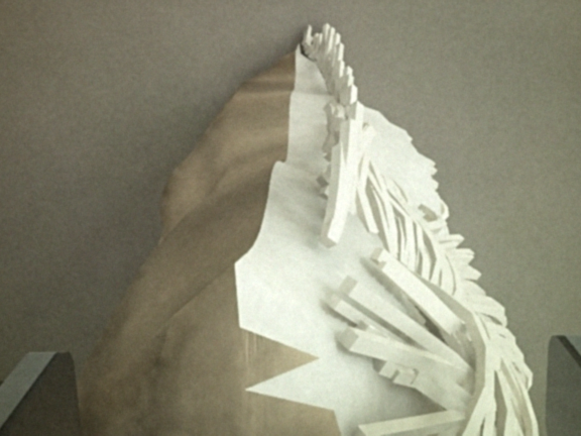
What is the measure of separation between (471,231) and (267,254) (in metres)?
0.452

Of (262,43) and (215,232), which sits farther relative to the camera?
(262,43)

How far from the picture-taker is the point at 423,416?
0.157 metres

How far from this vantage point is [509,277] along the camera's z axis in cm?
59.9

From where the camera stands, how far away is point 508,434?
17.8 cm

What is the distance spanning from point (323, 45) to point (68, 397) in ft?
1.205

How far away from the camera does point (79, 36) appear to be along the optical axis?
510mm

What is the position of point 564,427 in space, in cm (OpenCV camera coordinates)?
(4.6, 3.5, 13.7)

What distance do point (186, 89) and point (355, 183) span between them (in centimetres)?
33.5

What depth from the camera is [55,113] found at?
20.54 inches

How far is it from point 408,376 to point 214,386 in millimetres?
43

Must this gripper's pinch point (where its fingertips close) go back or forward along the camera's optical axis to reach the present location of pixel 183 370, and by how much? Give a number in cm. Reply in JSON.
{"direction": "back", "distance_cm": 1.9}

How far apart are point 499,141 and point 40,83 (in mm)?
308

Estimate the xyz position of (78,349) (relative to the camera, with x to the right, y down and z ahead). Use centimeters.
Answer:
(-14.8, 9.2, 57.2)

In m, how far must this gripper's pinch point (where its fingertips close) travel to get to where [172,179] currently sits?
0.239

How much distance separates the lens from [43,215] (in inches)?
21.28

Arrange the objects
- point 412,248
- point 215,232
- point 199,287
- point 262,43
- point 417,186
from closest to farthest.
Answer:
point 199,287 < point 215,232 < point 412,248 < point 417,186 < point 262,43

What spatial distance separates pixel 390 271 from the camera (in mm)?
179

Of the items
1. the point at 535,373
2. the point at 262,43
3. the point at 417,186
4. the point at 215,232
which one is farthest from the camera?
the point at 535,373

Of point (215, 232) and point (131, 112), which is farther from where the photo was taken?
point (131, 112)

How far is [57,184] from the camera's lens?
1.757 ft

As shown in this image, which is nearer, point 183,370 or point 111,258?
point 183,370

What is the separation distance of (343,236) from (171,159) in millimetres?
366

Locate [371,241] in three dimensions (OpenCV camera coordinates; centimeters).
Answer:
(2.0, 0.6, 20.4)

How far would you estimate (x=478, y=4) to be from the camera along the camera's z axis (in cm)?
53.5

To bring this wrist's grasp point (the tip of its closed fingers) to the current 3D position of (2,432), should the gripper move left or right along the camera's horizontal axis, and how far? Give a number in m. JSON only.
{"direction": "left", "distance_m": 0.044}

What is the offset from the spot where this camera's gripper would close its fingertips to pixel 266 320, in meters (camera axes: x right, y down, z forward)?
(-0.008, -0.014, -0.025)
